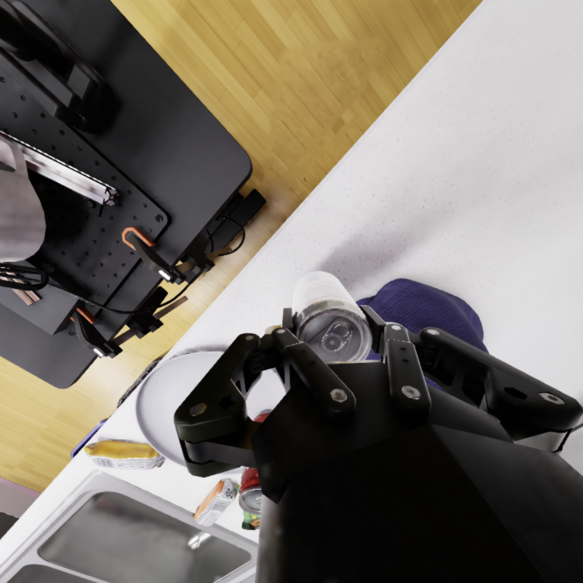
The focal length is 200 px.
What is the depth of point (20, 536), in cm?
44.1
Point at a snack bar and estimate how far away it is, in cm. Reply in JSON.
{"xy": [111, 450], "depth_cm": 33.5}
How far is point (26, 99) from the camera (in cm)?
25.3
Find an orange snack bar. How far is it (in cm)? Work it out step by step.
Location: (214, 510)
Endpoints: (207, 495), (225, 510)
Size in pixels = √((225 − 207)² + (510 − 495)²) = 23 px
Real size ≈ 4.4 cm
Depth = focal length × real size / size in pixels = 200 × 4.4 / 23 = 38.3 cm
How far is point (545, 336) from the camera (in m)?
0.299
